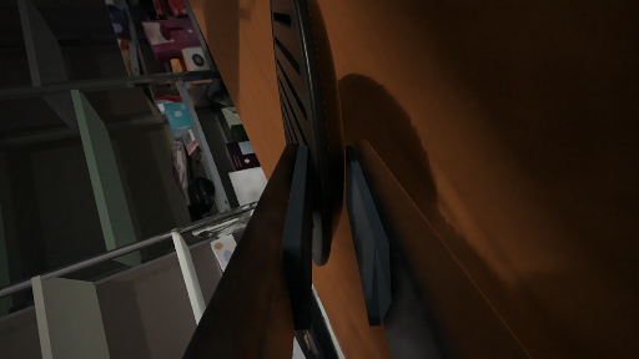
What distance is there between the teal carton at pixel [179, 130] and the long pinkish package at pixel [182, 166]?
24.3cm
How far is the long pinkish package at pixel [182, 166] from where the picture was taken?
137.3cm
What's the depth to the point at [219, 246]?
112.7cm
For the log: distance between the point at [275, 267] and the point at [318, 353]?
127.5cm
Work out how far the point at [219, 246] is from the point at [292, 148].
118.8cm
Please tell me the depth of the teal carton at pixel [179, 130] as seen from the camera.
146.0cm
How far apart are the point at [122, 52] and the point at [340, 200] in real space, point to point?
198.8cm
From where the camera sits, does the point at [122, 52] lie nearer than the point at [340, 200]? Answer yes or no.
no
